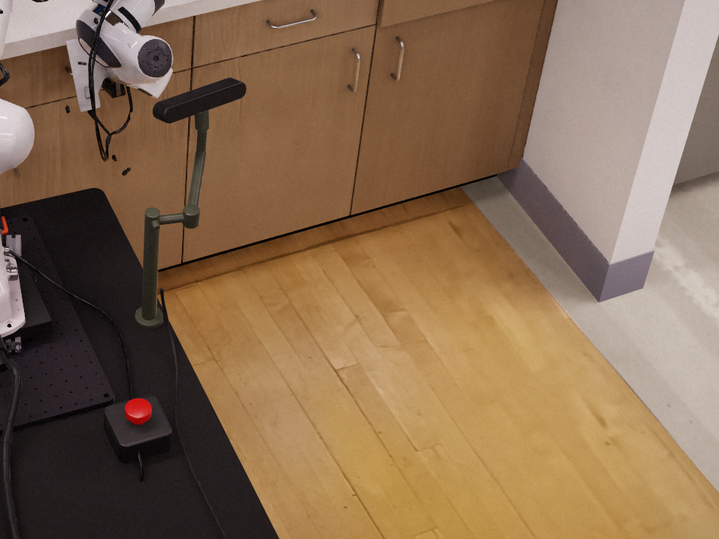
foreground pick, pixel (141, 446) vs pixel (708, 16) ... pixel (141, 446)
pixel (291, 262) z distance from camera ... 4.30 m
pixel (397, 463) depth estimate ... 3.90 m
